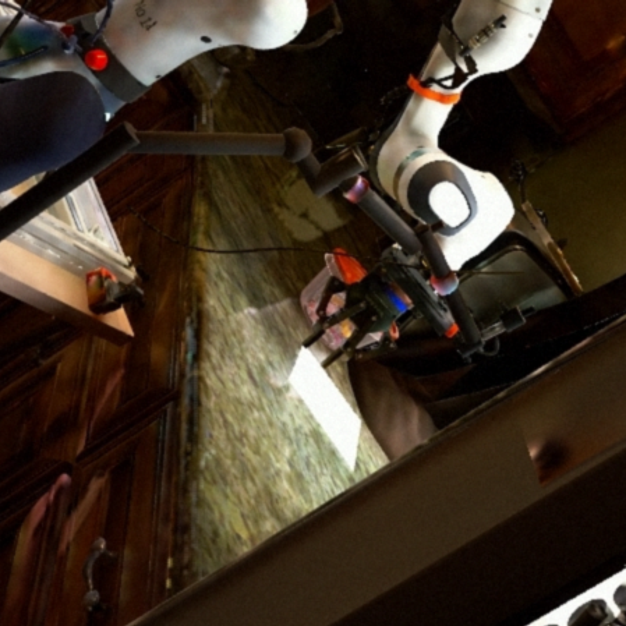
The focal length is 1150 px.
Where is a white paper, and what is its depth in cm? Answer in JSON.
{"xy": [306, 385], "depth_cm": 160.4}
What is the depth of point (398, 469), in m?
0.700
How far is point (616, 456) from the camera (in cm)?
60.5
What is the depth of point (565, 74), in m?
2.554
